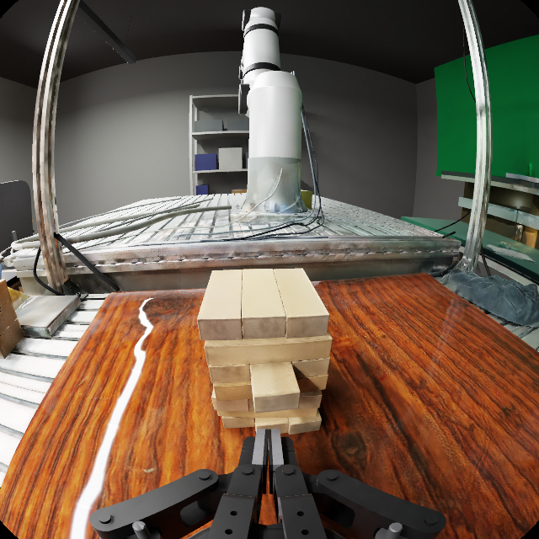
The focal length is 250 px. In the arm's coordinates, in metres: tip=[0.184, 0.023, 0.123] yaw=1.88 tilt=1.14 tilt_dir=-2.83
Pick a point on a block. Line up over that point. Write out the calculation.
Block: pixel (274, 354)
Spot straight below the gripper: (268, 471)
Offset right in the image ≈ 0.003 m
Offset up in the image ≈ 0.037 m
Image right, in the arm's axes = (cos(yaw), sin(yaw)) = (cos(1.88), sin(1.88)) = (-0.304, 0.953)
Image up, in the arm's axes = (-sin(yaw), cos(yaw)) = (-0.953, -0.304)
Move = offset right × image right + offset up × image up = 0.003 × (-0.304, 0.953) + 0.037 × (-0.953, -0.304) = (-0.036, -0.008) m
New position = tip + move = (0.184, 0.023) + (-0.036, -0.008) = (0.148, 0.015) m
Distance to move = √((-0.036)² + (-0.008)²) = 0.037 m
Already lined up (within 0.02 m)? 0.037 ≥ 0.02, so no
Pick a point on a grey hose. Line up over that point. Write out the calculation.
Grey hose: pixel (82, 237)
Spot straight below the gripper: (268, 471)
Offset right in the image ≈ -0.328 m
Offset up in the image ≈ 0.275 m
Image right, in the arm's axes = (cos(yaw), sin(yaw)) = (cos(1.88), sin(1.88)) = (-0.304, 0.953)
Image up, in the arm's axes = (-sin(yaw), cos(yaw)) = (-0.953, -0.304)
Move = offset right × image right + offset up × image up = -0.328 × (-0.304, 0.953) + 0.275 × (-0.953, -0.304) = (-0.162, -0.396) m
New position = tip + move = (0.184, 0.023) + (-0.162, -0.396) = (0.022, -0.373) m
Distance to move = √((-0.162)² + (-0.396)²) = 0.428 m
Already lined up (within 0.02 m)? 0.428 ≥ 0.02, so no
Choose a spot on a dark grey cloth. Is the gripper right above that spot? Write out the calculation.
Dark grey cloth: pixel (519, 306)
Spot straight below the gripper: (268, 471)
Offset right in the image ≈ 0.413 m
Offset up in the image ≈ 0.156 m
Image right, in the arm's axes = (cos(yaw), sin(yaw)) = (cos(1.88), sin(1.88)) = (-0.304, 0.953)
Image up, in the arm's axes = (-sin(yaw), cos(yaw)) = (-0.953, -0.304)
Move = offset right × image right + offset up × image up = 0.413 × (-0.304, 0.953) + 0.156 × (-0.953, -0.304) = (-0.274, 0.346) m
New position = tip + move = (0.184, 0.023) + (-0.274, 0.346) = (-0.090, 0.369) m
Distance to move = √((-0.274)² + 0.346²) = 0.441 m
Lined up (within 0.02 m)? 0.441 ≥ 0.02, so no
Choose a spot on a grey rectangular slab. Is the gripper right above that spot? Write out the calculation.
Grey rectangular slab: pixel (37, 310)
Spot straight below the gripper: (268, 471)
Offset right in the image ≈ -0.363 m
Offset up in the image ≈ 0.156 m
Image right, in the arm's axes = (cos(yaw), sin(yaw)) = (cos(1.88), sin(1.88)) = (-0.304, 0.953)
Image up, in the arm's axes = (-sin(yaw), cos(yaw)) = (-0.953, -0.304)
Move = offset right × image right + offset up × image up = -0.363 × (-0.304, 0.953) + 0.156 × (-0.953, -0.304) = (-0.038, -0.393) m
New position = tip + move = (0.184, 0.023) + (-0.038, -0.393) = (0.146, -0.370) m
Distance to move = √((-0.038)² + (-0.393)²) = 0.395 m
Lined up (within 0.02 m)? 0.395 ≥ 0.02, so no
